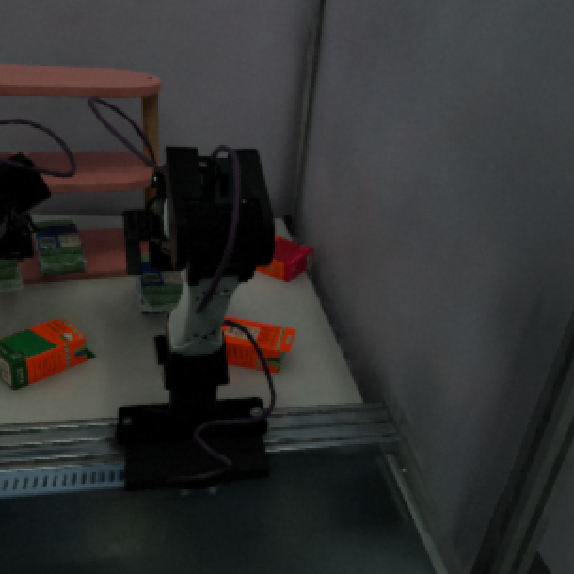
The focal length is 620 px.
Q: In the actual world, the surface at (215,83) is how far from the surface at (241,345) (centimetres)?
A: 68.2cm
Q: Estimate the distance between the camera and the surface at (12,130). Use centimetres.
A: 135.7cm
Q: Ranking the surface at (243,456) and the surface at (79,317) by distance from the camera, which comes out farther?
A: The surface at (79,317)
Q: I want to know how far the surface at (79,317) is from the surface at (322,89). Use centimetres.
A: 69.2cm
